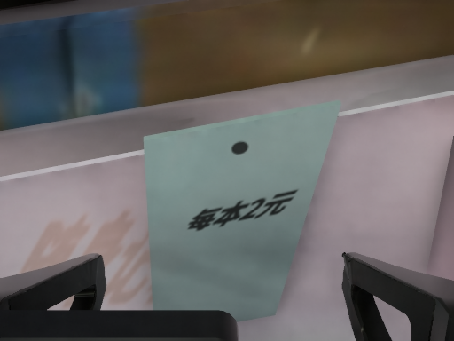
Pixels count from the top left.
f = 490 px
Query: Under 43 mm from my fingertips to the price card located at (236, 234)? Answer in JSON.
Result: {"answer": true}
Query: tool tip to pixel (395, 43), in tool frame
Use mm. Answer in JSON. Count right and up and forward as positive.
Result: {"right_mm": 73, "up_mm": 74, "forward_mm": 58}
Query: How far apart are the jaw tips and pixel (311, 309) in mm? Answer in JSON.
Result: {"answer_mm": 95}
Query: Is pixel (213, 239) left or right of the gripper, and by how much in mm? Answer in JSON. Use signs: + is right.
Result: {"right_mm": -4}
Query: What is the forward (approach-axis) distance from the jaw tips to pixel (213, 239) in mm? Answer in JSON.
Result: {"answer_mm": 17}
